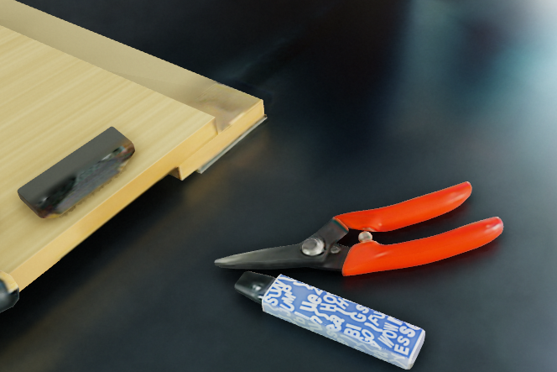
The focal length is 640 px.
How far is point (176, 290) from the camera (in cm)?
36.6
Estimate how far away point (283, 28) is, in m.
0.570
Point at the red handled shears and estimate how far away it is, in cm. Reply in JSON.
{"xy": [376, 259], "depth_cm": 36.8}
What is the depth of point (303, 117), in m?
0.480
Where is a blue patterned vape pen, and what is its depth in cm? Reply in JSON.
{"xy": [279, 300], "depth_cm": 34.6}
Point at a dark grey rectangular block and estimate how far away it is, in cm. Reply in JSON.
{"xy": [65, 178], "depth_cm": 37.2}
